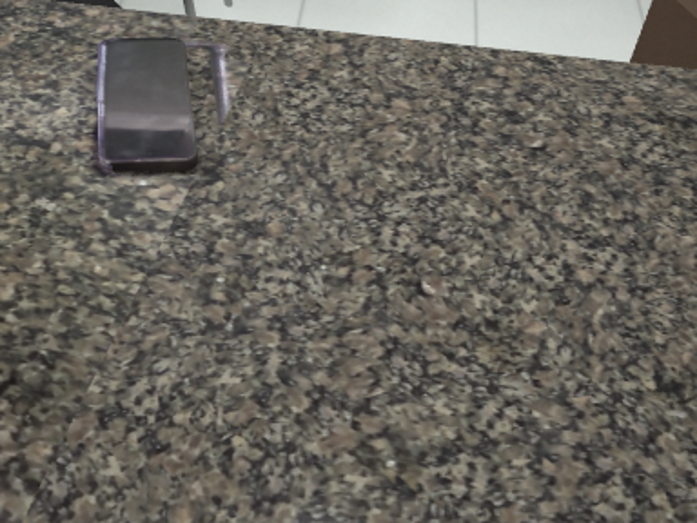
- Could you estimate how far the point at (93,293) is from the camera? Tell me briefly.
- Roughly 0.610 metres from the viewpoint.
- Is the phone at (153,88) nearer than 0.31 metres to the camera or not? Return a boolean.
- False
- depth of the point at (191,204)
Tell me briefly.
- 0.672 metres, roughly.
